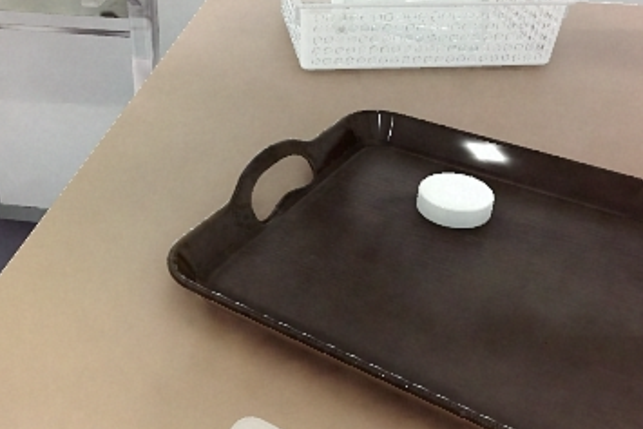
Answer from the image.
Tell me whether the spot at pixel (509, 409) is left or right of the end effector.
right
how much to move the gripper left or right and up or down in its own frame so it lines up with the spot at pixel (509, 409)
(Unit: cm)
13.0 cm to the right, 22.9 cm down
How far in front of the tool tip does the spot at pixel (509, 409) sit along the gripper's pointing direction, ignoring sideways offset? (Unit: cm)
19.9 cm
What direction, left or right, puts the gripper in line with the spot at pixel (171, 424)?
left
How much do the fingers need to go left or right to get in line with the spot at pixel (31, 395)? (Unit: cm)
12.1 cm to the left
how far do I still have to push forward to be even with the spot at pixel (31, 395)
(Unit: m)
0.213 m
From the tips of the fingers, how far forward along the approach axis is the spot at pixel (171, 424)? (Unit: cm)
19.3 cm
